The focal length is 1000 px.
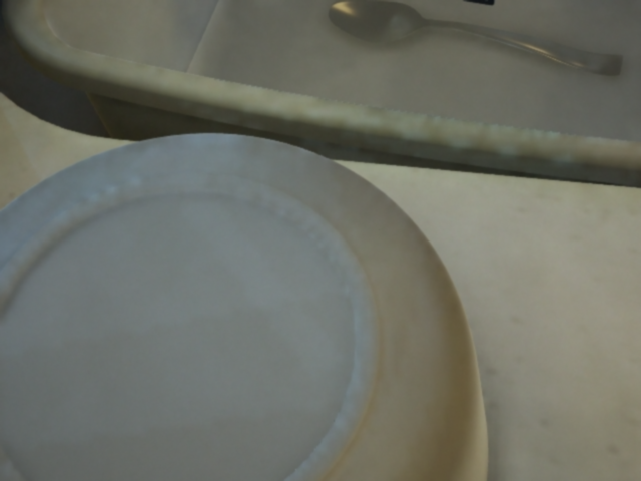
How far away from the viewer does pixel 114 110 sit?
506 millimetres

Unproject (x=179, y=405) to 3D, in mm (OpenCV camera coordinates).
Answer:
(-36, 42, 254)

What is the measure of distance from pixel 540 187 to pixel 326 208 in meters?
0.114

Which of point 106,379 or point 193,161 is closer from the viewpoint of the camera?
point 106,379

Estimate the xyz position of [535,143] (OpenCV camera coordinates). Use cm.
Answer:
(9.0, -4.0, 41.5)

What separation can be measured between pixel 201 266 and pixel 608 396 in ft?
0.457

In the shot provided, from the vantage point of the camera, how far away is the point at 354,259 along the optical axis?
0.271 metres

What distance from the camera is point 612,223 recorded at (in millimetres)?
353

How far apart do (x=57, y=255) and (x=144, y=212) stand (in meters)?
0.027

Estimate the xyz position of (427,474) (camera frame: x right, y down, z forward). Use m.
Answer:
(0.026, 0.058, 0.245)

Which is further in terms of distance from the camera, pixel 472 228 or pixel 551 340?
pixel 472 228

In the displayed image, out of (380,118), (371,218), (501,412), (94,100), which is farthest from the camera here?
(94,100)

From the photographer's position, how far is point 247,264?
10.81 inches

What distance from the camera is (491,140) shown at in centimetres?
41.8

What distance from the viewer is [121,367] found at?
0.261 m

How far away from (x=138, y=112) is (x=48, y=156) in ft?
0.382

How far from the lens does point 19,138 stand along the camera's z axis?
15.54 inches

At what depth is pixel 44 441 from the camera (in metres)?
0.251

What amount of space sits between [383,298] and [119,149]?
9.8 cm

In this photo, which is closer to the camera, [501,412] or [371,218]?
[371,218]

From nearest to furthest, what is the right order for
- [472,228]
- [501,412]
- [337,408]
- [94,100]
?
[337,408], [501,412], [472,228], [94,100]

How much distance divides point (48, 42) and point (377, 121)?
162mm

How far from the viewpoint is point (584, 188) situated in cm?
36.2
